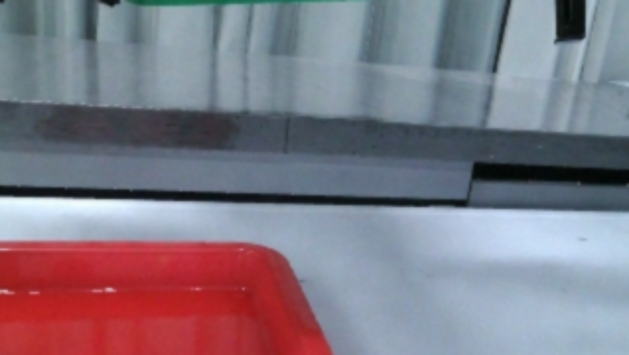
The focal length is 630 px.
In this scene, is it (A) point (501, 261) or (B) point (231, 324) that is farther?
(A) point (501, 261)

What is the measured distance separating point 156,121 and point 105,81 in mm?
151

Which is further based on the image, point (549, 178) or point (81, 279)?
point (549, 178)

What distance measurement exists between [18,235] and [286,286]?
0.255m

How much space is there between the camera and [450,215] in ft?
2.248

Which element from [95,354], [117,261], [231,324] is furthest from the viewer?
[117,261]

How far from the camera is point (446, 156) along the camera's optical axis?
0.684 m

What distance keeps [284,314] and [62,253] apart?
166 millimetres

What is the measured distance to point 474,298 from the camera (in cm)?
49.6

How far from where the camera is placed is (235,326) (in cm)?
41.6

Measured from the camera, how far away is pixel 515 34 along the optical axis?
4.306 ft

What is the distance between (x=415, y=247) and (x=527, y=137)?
20.8cm

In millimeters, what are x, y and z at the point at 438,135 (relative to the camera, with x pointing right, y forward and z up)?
(132, 675, 44)

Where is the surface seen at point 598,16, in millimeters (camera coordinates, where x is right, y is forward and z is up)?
(568, 1287, 321)

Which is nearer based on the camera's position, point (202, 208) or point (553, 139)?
point (202, 208)

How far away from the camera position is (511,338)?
442 millimetres

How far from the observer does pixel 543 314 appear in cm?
48.2

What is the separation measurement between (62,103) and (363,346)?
1.205 ft

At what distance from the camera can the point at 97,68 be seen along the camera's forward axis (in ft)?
2.691

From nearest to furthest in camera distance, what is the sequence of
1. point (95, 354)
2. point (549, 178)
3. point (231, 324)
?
point (95, 354) → point (231, 324) → point (549, 178)

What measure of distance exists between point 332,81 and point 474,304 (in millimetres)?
500

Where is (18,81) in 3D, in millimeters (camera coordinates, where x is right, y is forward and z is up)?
(-311, 671, 100)

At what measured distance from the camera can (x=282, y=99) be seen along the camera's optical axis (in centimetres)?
72.8
